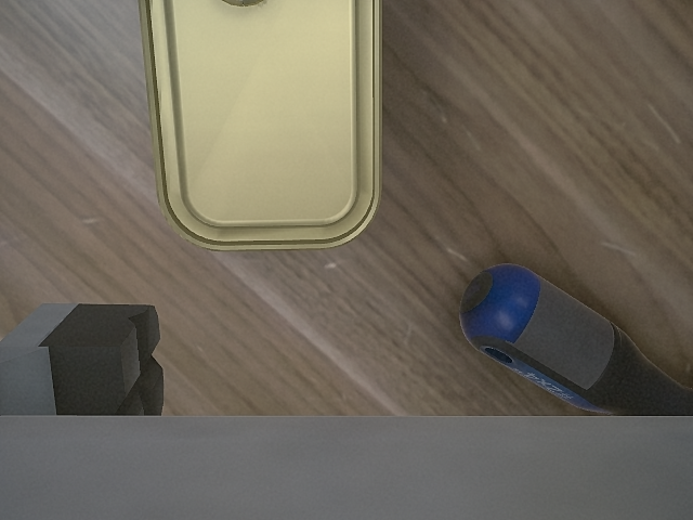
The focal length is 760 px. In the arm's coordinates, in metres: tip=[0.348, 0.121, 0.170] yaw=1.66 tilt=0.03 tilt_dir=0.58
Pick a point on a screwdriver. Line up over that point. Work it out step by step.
Screwdriver: at (518, 320)
Spot straight below the gripper: (375, 140)
Error right in the picture ≈ 0.046 m
Error up in the picture ≈ -0.054 m
Picture right, in the arm's axes = (cos(yaw), sin(yaw)) = (cos(1.66), sin(1.66)) = (-0.089, 0.996)
Picture up, in the arm's axes = (-sin(yaw), cos(yaw)) = (-0.996, -0.089)
Move = error right × picture right + error up × picture up = 0.046 × (-0.089, 0.996) + (-0.054) × (-0.996, -0.089) = (0.050, 0.051) m
New position = tip + move = (0.348, 0.121) + (0.050, 0.051) = (0.398, 0.172) m
Distance to move = √(0.050² + 0.051²) = 0.071 m
Lined up before the move (within 0.02 m)? 0.071 ≥ 0.02, so no
